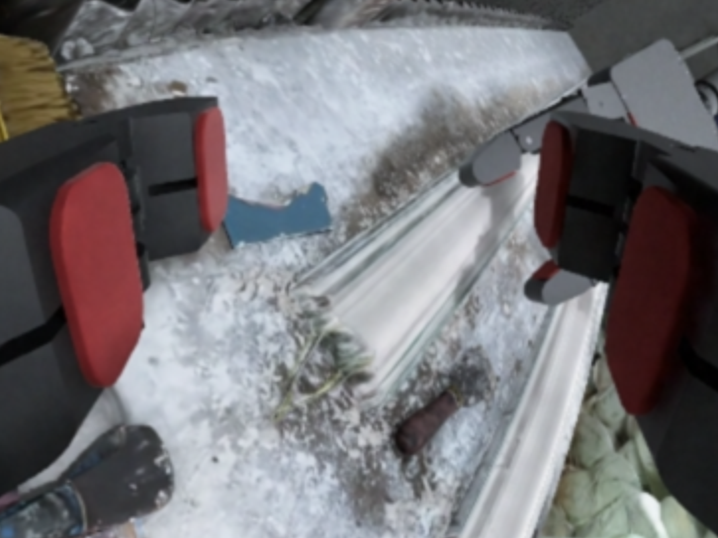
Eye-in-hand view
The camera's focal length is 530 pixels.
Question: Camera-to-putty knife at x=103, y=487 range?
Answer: About 9.5 in.

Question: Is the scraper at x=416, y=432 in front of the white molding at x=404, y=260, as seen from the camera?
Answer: yes

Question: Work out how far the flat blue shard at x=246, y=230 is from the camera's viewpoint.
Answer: Maybe 15.6 in.

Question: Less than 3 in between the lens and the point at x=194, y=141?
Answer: no

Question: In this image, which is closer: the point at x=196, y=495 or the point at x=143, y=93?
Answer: The point at x=196, y=495.

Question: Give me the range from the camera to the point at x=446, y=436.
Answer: 18.9 in, roughly.

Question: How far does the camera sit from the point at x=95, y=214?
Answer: I'd say 2.9 in.

